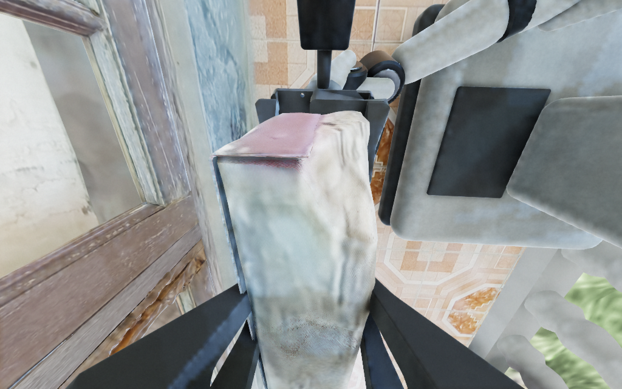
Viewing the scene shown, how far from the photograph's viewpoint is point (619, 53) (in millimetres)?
303

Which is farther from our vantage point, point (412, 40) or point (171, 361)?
point (412, 40)

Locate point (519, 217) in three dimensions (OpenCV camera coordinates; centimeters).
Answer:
(44.9, 5.0, 42.4)

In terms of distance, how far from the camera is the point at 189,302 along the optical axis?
1.195ft

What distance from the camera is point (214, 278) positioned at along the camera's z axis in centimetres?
44.3

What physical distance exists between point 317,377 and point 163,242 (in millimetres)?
297

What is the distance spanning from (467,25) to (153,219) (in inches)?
18.61

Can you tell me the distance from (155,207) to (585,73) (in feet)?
2.27

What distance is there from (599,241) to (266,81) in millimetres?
862

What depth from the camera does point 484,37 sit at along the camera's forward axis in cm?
24.2

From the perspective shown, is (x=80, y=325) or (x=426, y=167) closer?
(x=80, y=325)

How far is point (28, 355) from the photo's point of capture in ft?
0.53

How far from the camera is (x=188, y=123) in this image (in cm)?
33.1

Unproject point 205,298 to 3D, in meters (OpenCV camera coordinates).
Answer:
(-0.219, 0.216, 0.408)

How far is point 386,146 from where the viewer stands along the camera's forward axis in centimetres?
56.0

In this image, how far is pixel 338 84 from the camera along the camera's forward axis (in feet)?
0.76

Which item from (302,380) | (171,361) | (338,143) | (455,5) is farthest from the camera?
(455,5)

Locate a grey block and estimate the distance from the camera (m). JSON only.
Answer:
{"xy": [276, 252], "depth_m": 0.058}
